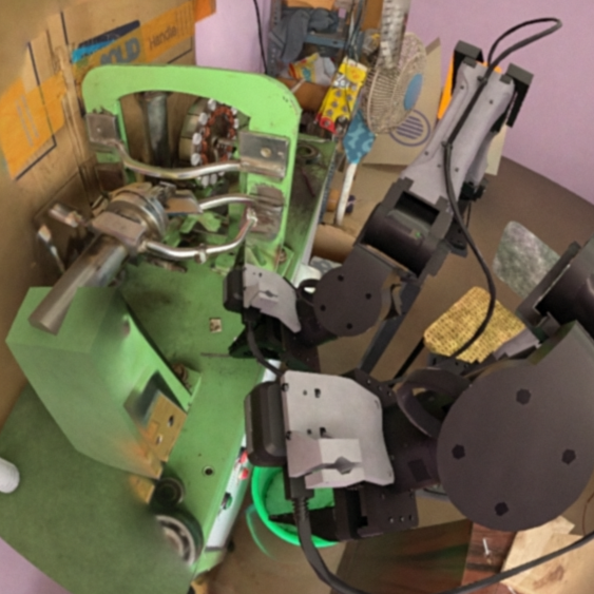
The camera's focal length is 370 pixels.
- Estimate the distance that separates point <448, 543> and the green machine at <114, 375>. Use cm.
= 58
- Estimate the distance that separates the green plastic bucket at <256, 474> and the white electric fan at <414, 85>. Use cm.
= 125
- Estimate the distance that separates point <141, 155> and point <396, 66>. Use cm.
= 82
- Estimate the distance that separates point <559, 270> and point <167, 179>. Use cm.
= 62
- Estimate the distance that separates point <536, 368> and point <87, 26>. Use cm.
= 55
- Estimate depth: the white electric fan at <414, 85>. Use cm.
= 109
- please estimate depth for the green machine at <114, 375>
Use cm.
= 28
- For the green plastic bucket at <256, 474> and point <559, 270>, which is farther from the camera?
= green plastic bucket at <256, 474>
